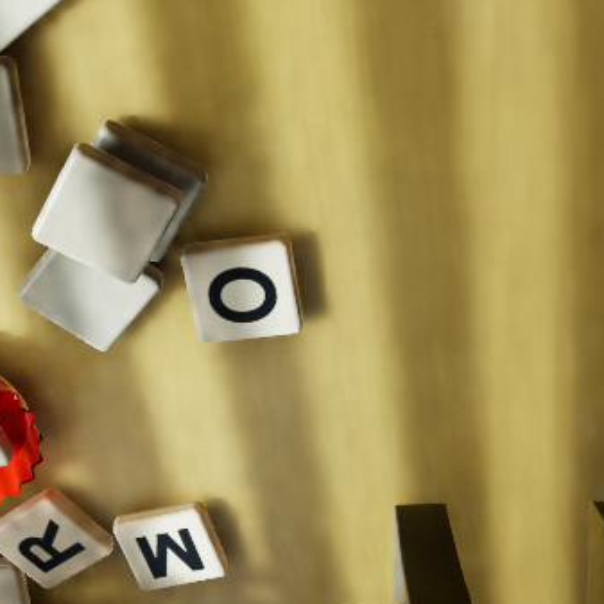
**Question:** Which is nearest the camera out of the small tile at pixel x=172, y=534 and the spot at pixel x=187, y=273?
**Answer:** the spot at pixel x=187, y=273

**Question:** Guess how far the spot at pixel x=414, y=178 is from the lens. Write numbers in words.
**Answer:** one hundred ninety-nine millimetres

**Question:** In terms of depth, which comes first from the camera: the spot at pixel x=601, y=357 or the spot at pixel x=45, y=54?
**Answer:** the spot at pixel x=45, y=54

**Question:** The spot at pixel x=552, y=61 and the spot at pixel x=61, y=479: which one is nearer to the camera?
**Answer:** the spot at pixel x=552, y=61

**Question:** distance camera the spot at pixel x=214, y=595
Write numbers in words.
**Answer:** two hundred fifty-two millimetres

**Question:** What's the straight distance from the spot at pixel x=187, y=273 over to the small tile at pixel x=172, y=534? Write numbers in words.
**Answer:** sixty-one millimetres

